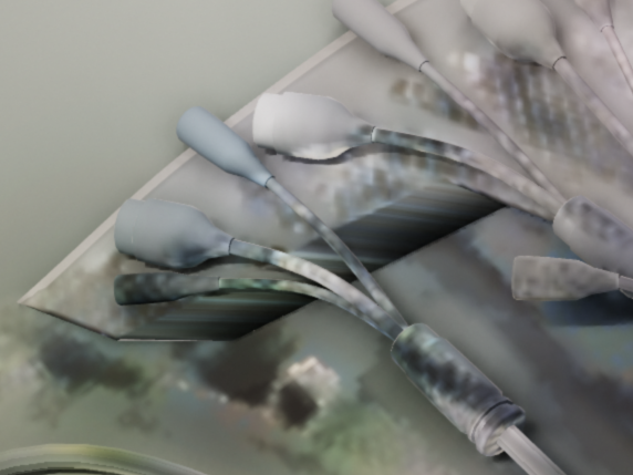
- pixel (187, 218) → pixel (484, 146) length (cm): 8.7
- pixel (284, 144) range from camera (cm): 66.5
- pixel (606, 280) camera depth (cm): 61.1
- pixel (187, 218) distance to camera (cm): 65.2
